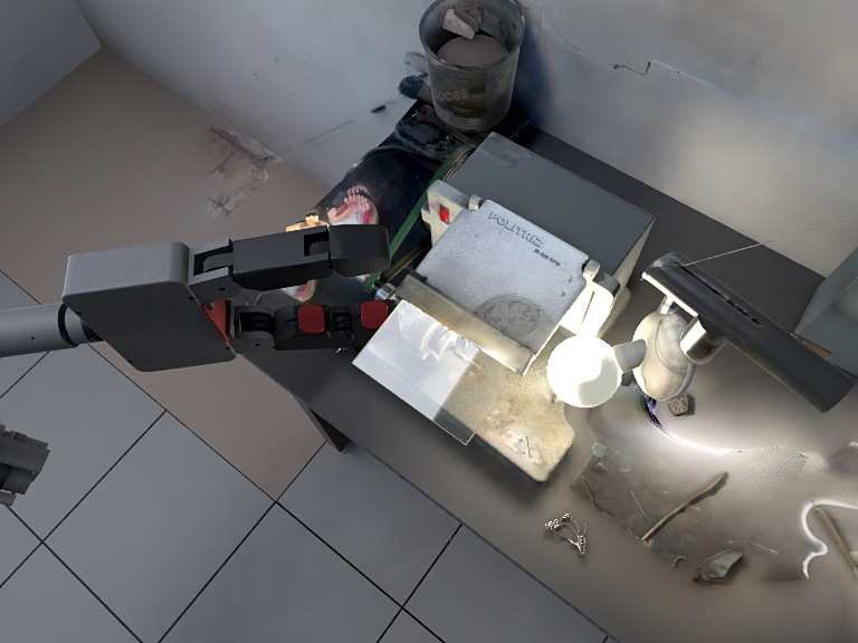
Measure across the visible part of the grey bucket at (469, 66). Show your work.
Real span ≈ 13.7 cm
Opposite edges: (428, 66), (517, 66)
Apparent span = 517 - 428 = 89 px
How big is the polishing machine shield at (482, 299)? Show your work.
Real span ≈ 24.1 cm
Opposite edges: (408, 403), (536, 225)
Apparent span = √((536 - 408)² + (403 - 225)²) = 219 px
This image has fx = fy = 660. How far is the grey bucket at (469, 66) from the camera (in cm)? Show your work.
Distance = focal length · real span / apparent span = 660 · 13.7 / 89 = 101.6 cm
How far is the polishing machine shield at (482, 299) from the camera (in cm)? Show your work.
Distance = focal length · real span / apparent span = 660 · 24.1 / 219 = 72.6 cm
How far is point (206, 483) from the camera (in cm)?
166.4
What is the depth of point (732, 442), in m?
0.931
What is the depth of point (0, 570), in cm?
160.1
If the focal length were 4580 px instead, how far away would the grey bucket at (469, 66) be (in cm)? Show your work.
Distance = focal length · real span / apparent span = 4580 · 13.7 / 89 = 705.0 cm
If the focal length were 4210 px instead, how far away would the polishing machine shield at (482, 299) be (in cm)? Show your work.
Distance = focal length · real span / apparent span = 4210 · 24.1 / 219 = 463.3 cm
